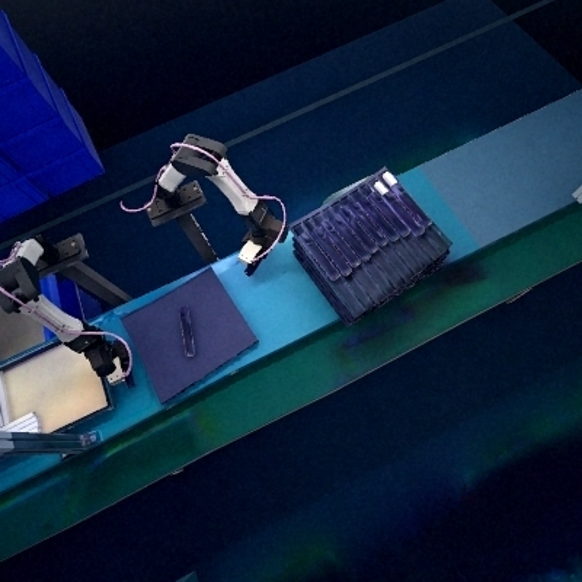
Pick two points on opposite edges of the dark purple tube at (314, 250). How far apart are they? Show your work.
Real size ≈ 18.0 cm
Opposite edges: (302, 234), (337, 279)
Size in pixels = √((337 − 302)² + (279 − 234)²) = 57 px
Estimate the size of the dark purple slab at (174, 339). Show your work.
Real size ≈ 38.0 cm
Opposite edges: (141, 361), (233, 302)
Size in pixels = √((233 − 141)² + (361 − 302)²) = 109 px
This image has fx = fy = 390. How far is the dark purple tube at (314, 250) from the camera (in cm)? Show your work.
Depth = focal length × real size / size in pixels = 390 × 18.0 / 57 = 123.2 cm
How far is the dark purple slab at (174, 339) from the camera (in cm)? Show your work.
Depth = focal length × real size / size in pixels = 390 × 38.0 / 109 = 136.0 cm
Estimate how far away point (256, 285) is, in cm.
143.9
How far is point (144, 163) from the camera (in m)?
2.71
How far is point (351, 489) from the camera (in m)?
1.90
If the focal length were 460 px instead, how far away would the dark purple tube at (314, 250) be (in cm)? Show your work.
Depth = focal length × real size / size in pixels = 460 × 18.0 / 57 = 145.3 cm
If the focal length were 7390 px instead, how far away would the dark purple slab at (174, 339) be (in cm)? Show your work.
Depth = focal length × real size / size in pixels = 7390 × 38.0 / 109 = 2576.3 cm
